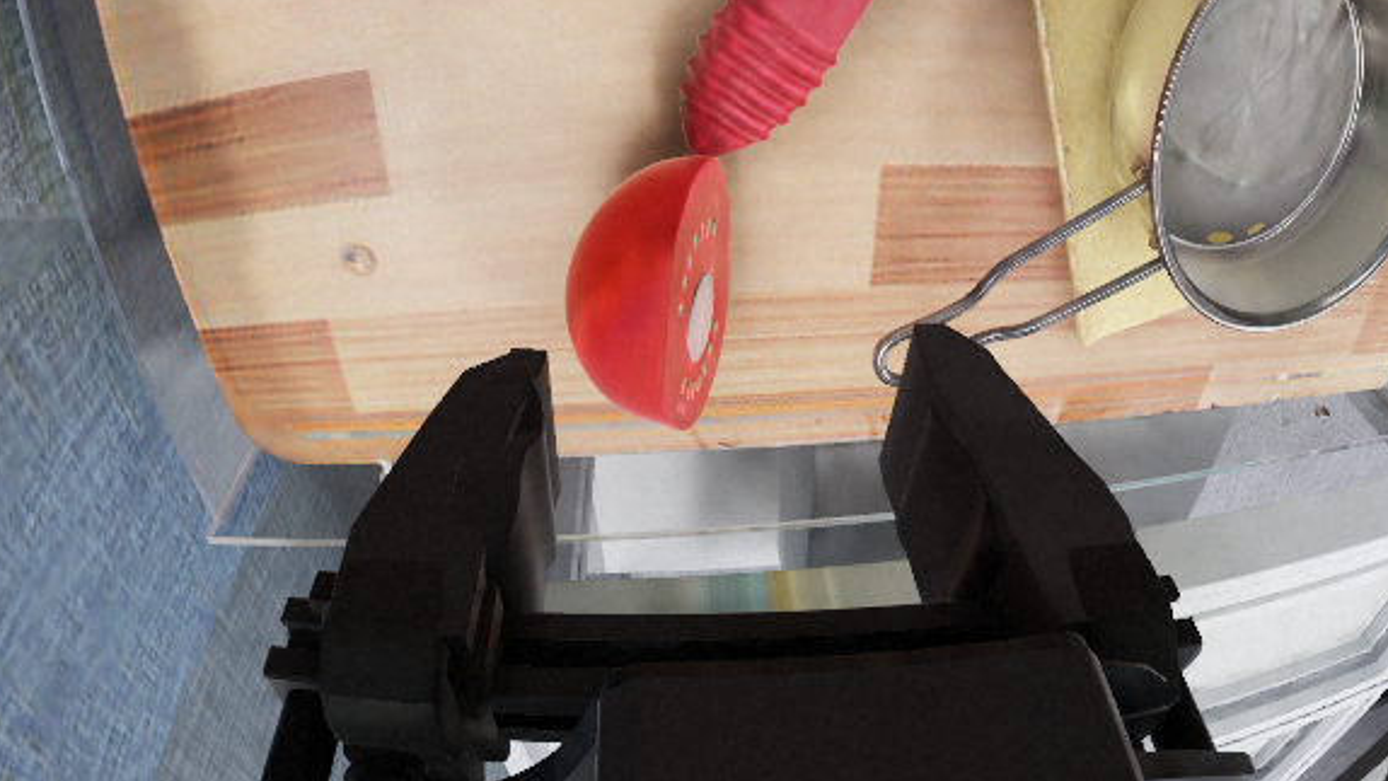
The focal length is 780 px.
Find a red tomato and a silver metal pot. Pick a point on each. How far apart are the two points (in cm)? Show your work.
Red tomato: pixel (673, 281), depth ≈ 13.2 cm
Silver metal pot: pixel (1314, 47), depth ≈ 13.1 cm
Difference in the image plane ≈ 17.2 cm
Depth difference = 13.2 - 13.1 = 0.1 cm
Total distance = √(difference in the image plane² + depth difference²) = √(17.2² + 0.1²) = 17.2 cm
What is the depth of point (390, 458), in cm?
21.6
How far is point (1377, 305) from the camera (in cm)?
18.0
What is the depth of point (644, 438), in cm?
21.0
